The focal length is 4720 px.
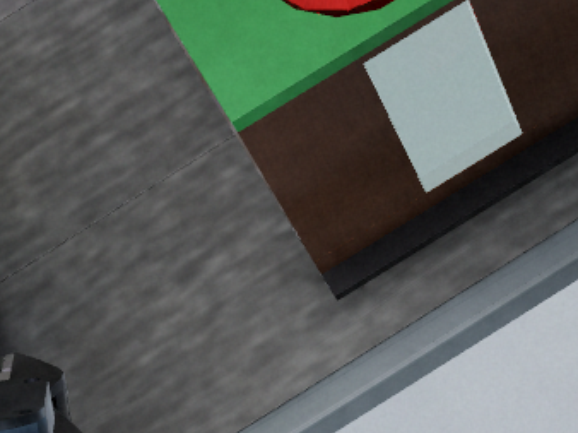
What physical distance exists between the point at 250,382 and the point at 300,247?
49 millimetres

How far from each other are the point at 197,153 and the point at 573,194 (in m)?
0.129

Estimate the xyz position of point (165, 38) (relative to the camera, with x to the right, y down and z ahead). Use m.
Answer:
(-0.042, -0.060, 1.607)

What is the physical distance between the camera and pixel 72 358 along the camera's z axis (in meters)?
1.579

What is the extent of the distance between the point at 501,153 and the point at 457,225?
0.095 feet

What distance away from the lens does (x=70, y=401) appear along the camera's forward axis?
157.5 centimetres

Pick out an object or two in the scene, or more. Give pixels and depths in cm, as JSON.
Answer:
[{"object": "box", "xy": [436, 134], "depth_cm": 151.0}]

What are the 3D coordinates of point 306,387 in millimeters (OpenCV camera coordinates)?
(6, 57, 1562)

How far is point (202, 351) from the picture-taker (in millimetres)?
1572

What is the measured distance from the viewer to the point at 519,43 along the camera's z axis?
58.23 inches

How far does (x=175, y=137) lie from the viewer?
159.6 cm

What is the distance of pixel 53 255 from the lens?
5.219ft

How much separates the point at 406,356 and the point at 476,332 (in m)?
0.026

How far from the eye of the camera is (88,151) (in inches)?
62.98

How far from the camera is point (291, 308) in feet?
5.155
